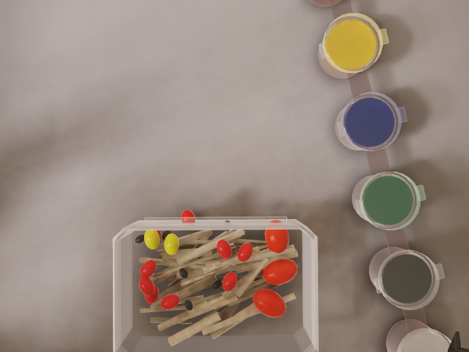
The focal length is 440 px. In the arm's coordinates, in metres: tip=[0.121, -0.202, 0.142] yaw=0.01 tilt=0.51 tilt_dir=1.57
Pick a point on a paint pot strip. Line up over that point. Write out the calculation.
Paint pot strip: pixel (353, 42)
Going straight down, the gripper lands at: (230, 292)
Gap right in the picture ≈ 0.046 m
Gap up in the picture ≈ 0.094 m
Picture right, in the arm's axes = (cos(yaw), sin(yaw)) = (cos(0.01), sin(0.01)) = (1.000, 0.010)
Picture up, in the arm's axes = (-sin(yaw), cos(yaw)) = (-0.010, 1.000)
Move = gap right × picture right + gap up × picture up = 0.046 × (1.000, 0.010) + 0.094 × (-0.010, 1.000) = (0.045, 0.094) m
Goal = tip + move = (0.121, -0.202) + (0.045, 0.094) = (0.166, -0.108) m
Length of the move = √(0.045² + 0.094²) = 0.104 m
Lined up to begin with (within 0.02 m)? 0.104 ≥ 0.02, so no
